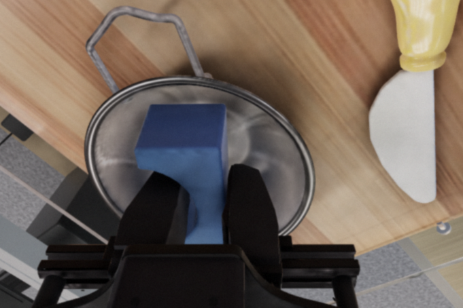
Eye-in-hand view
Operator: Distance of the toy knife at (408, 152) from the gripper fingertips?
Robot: Around 8.8 cm
